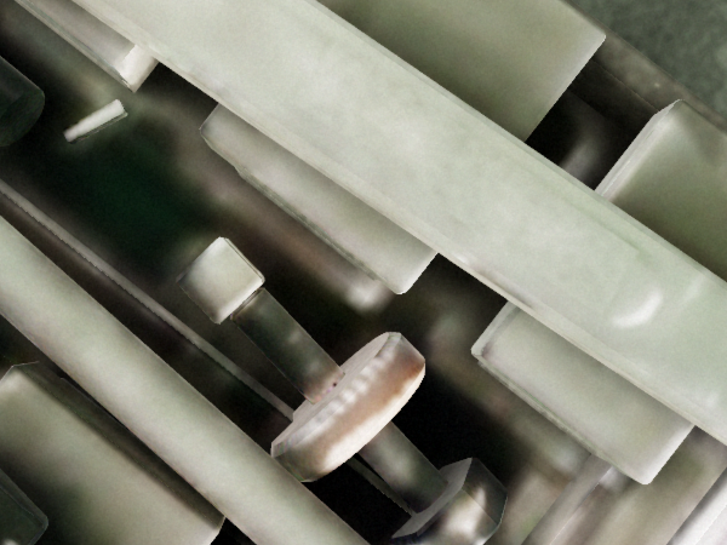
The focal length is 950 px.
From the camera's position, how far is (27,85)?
7.06 inches

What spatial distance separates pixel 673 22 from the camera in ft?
0.695

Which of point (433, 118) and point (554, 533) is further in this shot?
point (554, 533)

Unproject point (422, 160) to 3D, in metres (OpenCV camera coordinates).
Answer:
(0.009, -0.018, 0.153)

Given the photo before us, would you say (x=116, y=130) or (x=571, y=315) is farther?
(x=116, y=130)

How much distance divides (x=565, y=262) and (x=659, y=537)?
0.197 ft

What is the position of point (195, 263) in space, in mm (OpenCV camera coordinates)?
(-30, -2, 168)

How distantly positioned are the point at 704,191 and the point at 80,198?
4.72 inches

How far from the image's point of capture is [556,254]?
0.502 ft

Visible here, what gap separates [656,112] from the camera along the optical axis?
7.01 inches

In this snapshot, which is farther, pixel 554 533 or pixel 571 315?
pixel 554 533

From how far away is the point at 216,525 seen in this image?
160 millimetres

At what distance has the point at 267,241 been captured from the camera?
194 millimetres

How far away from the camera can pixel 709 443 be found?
0.582 feet

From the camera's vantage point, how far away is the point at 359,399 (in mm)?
160

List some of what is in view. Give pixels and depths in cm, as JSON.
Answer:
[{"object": "small white bar", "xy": [72, 136], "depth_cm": 19.1}, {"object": "large wrench", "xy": [376, 121], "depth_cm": 15.3}, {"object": "metal bolt", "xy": [436, 499], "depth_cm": 17.3}]

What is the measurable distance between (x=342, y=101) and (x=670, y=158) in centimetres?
5.7

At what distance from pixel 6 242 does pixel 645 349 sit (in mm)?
107
